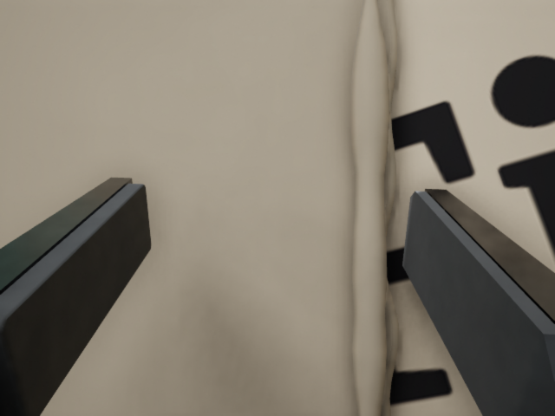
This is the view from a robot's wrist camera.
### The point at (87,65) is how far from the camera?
Around 11.2 cm.

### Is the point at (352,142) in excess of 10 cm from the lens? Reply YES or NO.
NO

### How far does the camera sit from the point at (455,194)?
8.5 cm or so.

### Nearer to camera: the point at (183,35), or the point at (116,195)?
The point at (116,195), it seems.

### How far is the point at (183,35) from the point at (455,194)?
roughly 7.9 cm

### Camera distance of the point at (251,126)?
9.7 cm from the camera.

